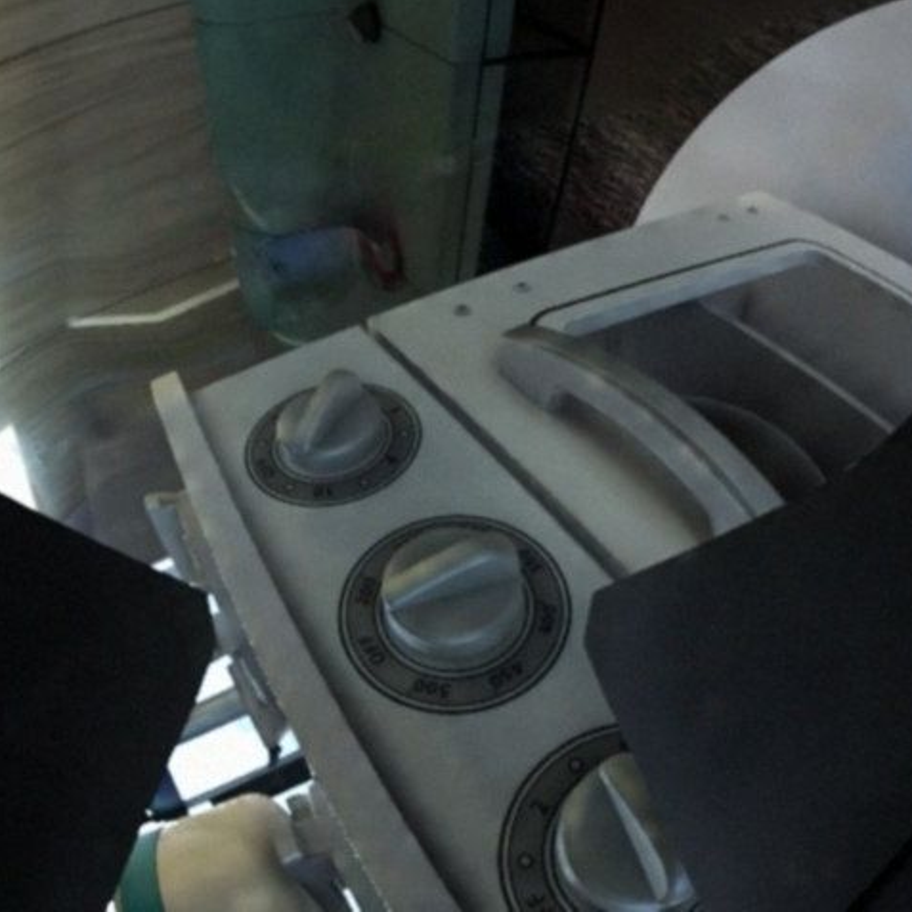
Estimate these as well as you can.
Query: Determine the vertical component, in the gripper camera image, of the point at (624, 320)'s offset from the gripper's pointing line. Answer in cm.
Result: up by 3cm
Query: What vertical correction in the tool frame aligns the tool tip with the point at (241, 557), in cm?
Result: down by 2cm
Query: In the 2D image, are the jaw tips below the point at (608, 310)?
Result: yes
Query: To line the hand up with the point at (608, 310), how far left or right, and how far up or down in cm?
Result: right by 9cm; up by 3cm
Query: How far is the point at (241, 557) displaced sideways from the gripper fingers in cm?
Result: left by 4cm
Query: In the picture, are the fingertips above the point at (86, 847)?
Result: yes
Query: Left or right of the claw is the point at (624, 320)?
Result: right
